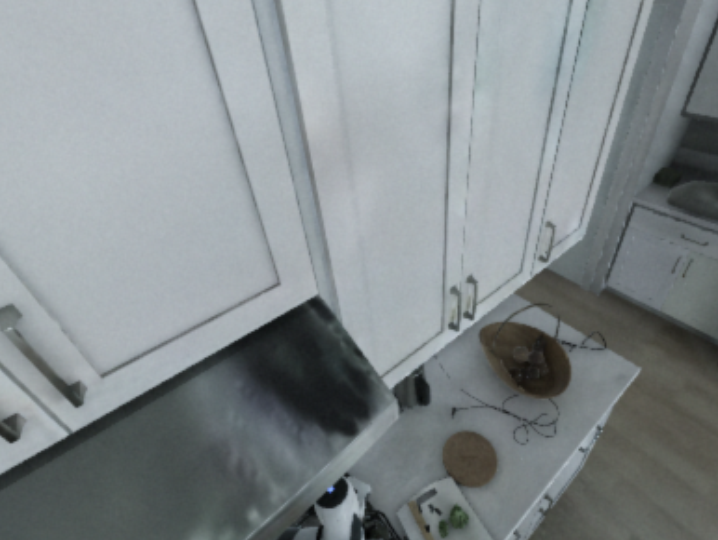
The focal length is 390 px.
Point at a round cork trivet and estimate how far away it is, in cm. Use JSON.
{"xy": [473, 453], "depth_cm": 135.7}
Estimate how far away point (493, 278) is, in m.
1.135
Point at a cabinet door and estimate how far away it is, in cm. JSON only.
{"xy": [6, 179], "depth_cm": 36.6}
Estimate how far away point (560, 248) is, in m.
1.359
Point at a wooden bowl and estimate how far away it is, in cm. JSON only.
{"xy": [505, 343], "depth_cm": 172.1}
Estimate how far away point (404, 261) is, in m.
0.821
